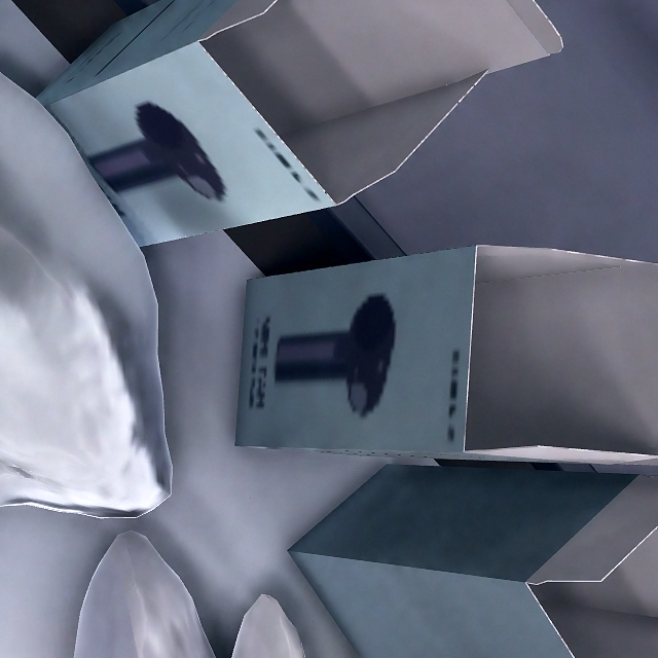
Point (649, 268) and the open blue box at (327, 373): distance (cm)? -> 13.6 centimetres
Can you tell how far the open blue box at (327, 373) is from the camera (cm)? -> 72.9 centimetres
Of point (348, 527) and point (235, 13), which has the smaller depth? -> point (235, 13)
Point (605, 403): less than 110 centimetres from camera? -> yes
Point (60, 80) vs point (393, 6), which is nearer the lens? -> point (393, 6)
Can you measure point (60, 80) to point (24, 219) (cm)? -> 8.3 centimetres
how about point (24, 219), is it farther than 100 centimetres from the camera -> no
